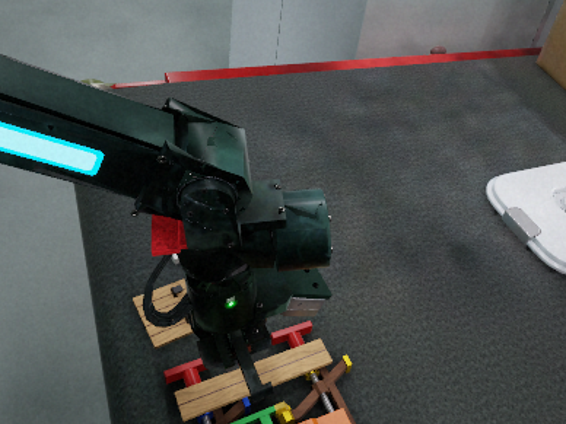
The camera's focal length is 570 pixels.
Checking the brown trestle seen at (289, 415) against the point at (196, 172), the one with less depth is the point at (196, 172).
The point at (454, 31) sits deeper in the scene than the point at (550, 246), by five hundred fifty-nine millimetres.
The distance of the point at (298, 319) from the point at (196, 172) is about three hundred sixty-nine millimetres.
